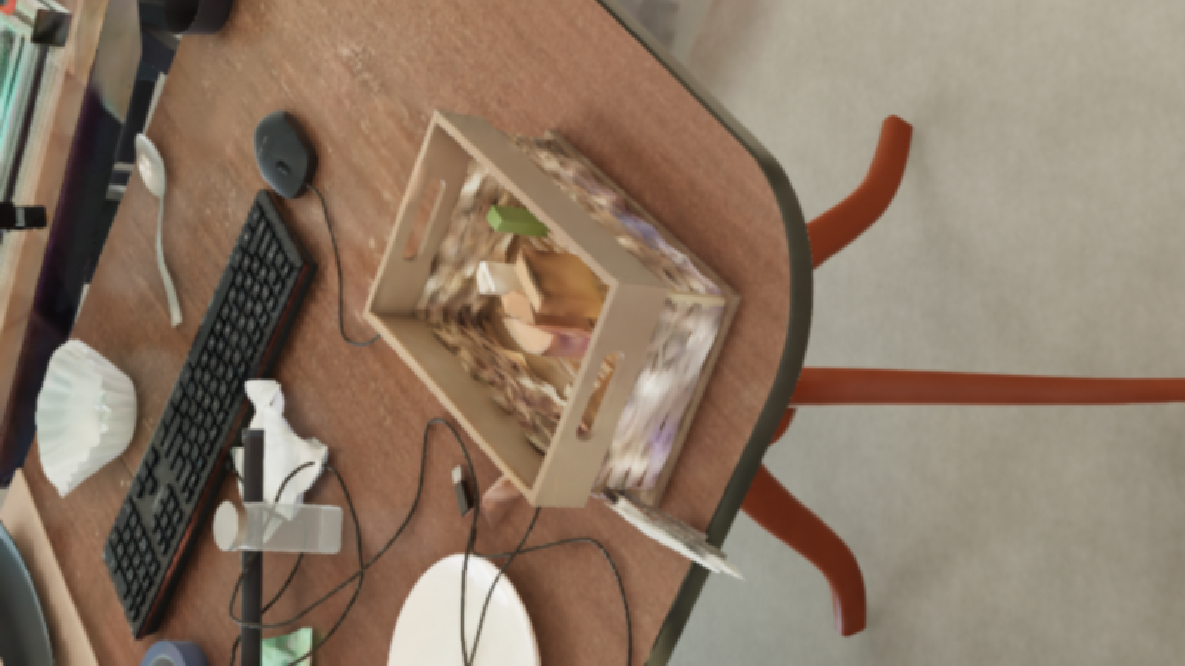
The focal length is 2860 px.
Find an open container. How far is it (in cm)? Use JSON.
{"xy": [540, 440], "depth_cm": 225.1}
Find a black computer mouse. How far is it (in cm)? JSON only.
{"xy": [274, 136], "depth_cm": 270.3}
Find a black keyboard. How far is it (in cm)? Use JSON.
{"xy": [260, 268], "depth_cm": 271.6}
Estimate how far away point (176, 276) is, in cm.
288.3
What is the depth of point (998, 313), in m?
3.060
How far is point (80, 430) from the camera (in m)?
2.970
